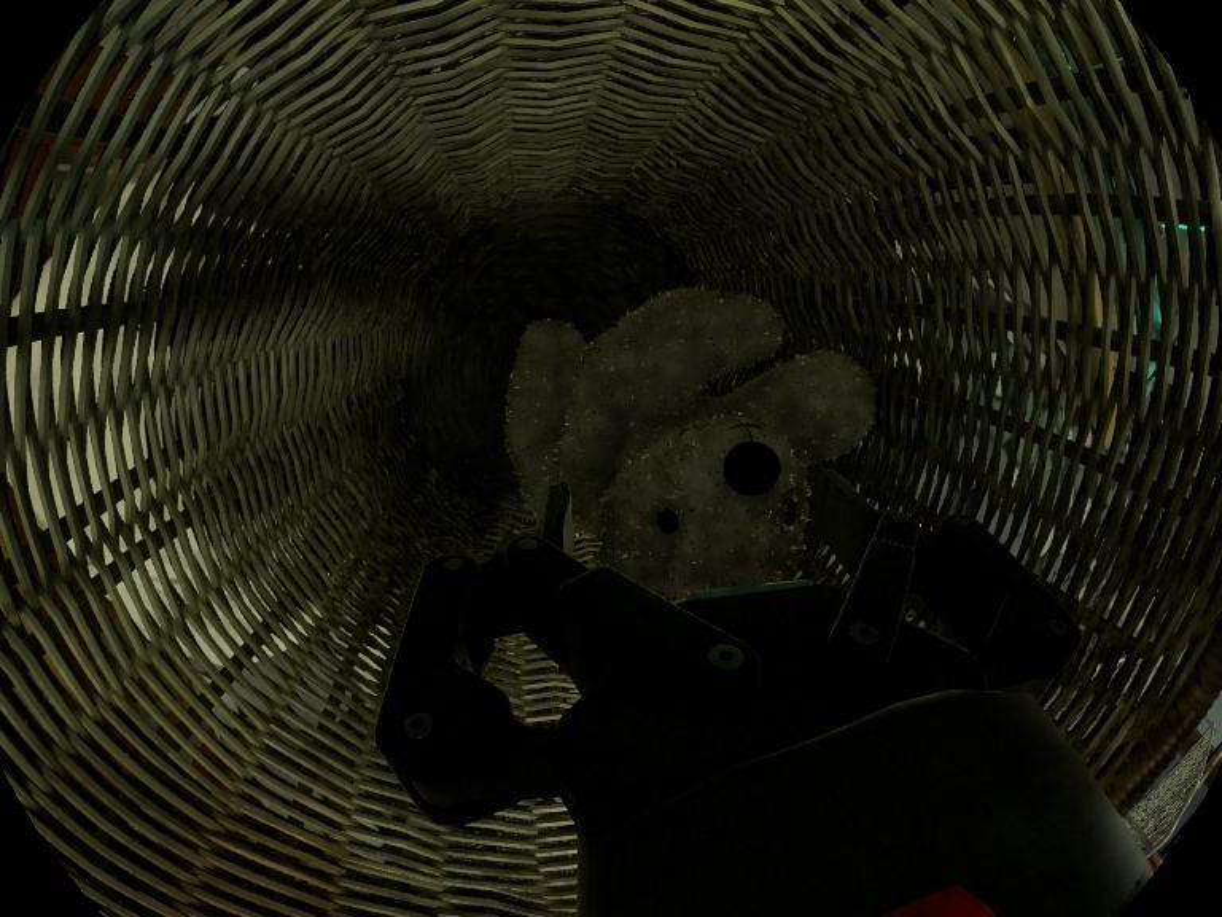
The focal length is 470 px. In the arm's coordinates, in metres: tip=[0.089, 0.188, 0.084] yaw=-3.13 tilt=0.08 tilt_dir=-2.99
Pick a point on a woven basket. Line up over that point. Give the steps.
Woven basket: pixel (568, 169)
Spot straight below the gripper: (644, 414)
Gap right in the image ≈ -0.037 m
Gap up in the image ≈ 0.128 m
Image right, in the arm's axes = (cos(yaw), sin(yaw)) = (cos(-3.13), sin(-3.13)) = (-1.000, -0.012)
Image up, in the arm's axes = (-sin(yaw), cos(yaw)) = (0.012, -1.000)
Move = gap right × image right + gap up × image up = -0.037 × (-1.000, -0.012) + 0.128 × (0.012, -1.000) = (0.039, -0.128) m
Goal = tip + move = (0.089, 0.188) + (0.039, -0.128) = (0.128, 0.060) m
Distance to move = √(0.039² + (-0.128)²) = 0.134 m
Lined up to begin with (within 0.02 m)? 0.134 ≥ 0.02, so no
